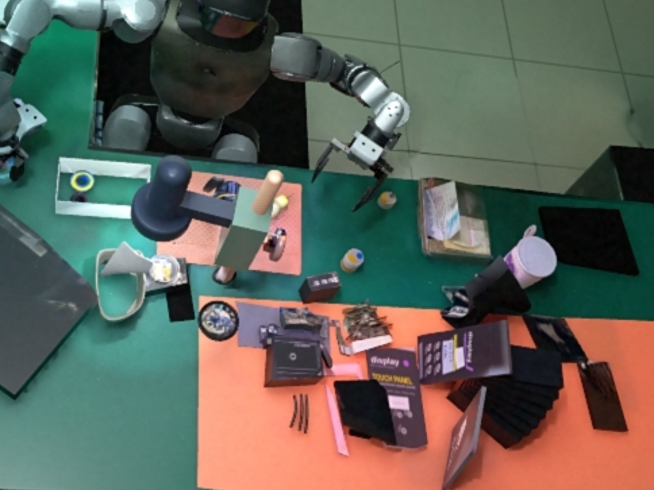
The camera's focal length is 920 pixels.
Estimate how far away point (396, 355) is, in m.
1.633
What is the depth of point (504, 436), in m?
1.572
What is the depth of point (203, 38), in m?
1.531
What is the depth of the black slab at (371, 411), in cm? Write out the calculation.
Actual size: about 8.9 cm
Endpoints: (340, 418), (390, 408)
Size in pixels = sqrt((390 - 340)^2 + (418 - 408)^2) = 51 px
Distance = focal length * actual size / size in pixels = 920 * 8.9 / 51 = 160.5 cm
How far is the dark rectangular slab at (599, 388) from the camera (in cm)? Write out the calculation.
Actual size: about 12.2 cm
Endpoints: (592, 362), (610, 430)
Size in pixels = sqrt((610 - 592)^2 + (430 - 362)^2) = 70 px
Distance = focal length * actual size / size in pixels = 920 * 12.2 / 70 = 160.3 cm
